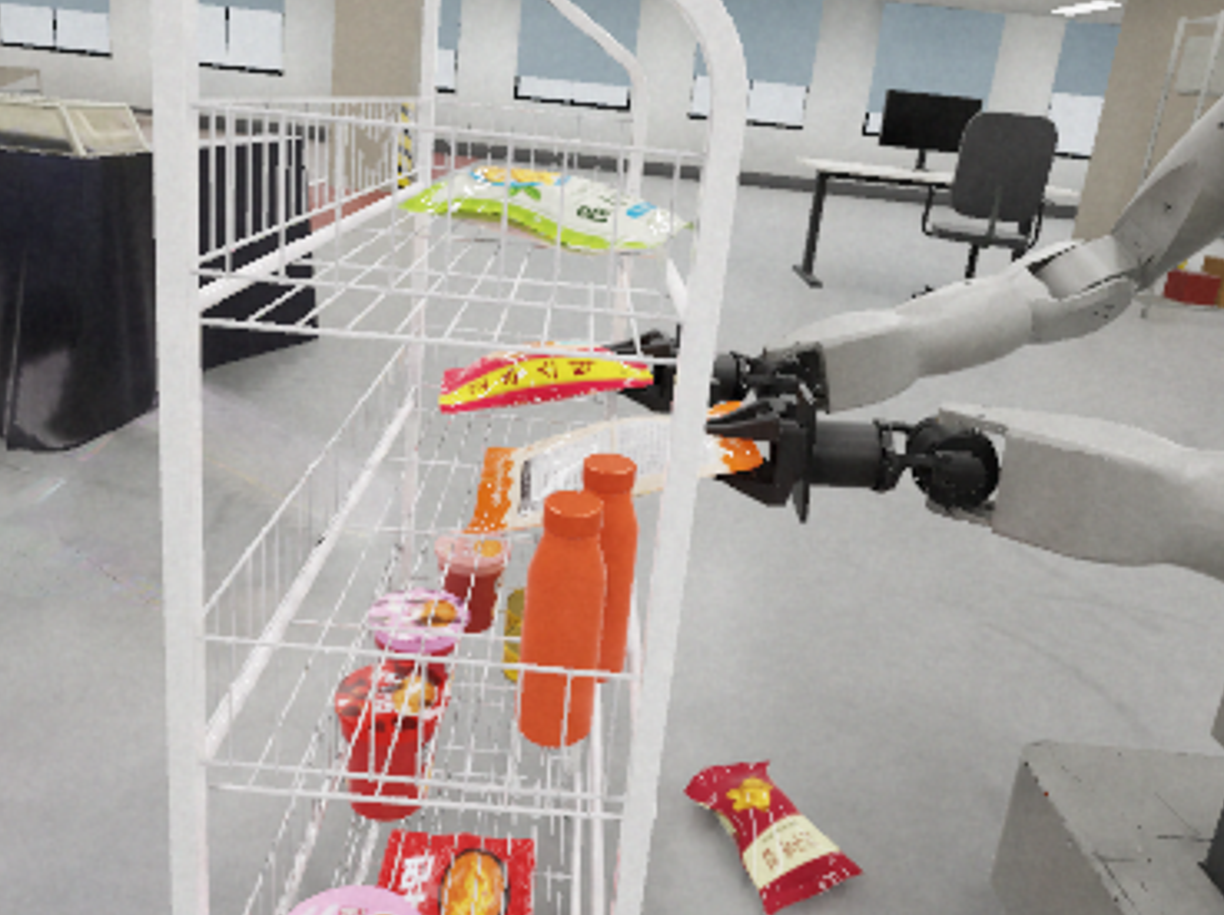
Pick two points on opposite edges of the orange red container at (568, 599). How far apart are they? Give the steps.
Actual span ≈ 4.7 cm
Endpoints: (524, 596), (603, 603)
Apparent span = √((603 − 524)² + (603 − 596)²) = 79 px
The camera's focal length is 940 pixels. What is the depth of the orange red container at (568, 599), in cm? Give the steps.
Depth = focal length × actual span ÷ apparent span = 940 × 4.7 ÷ 79 = 55.9 cm
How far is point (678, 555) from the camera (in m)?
0.464
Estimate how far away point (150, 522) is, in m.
2.023
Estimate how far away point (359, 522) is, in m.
2.121
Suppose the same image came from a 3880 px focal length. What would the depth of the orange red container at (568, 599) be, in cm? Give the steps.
Depth = focal length × actual span ÷ apparent span = 3880 × 4.7 ÷ 79 = 230.8 cm
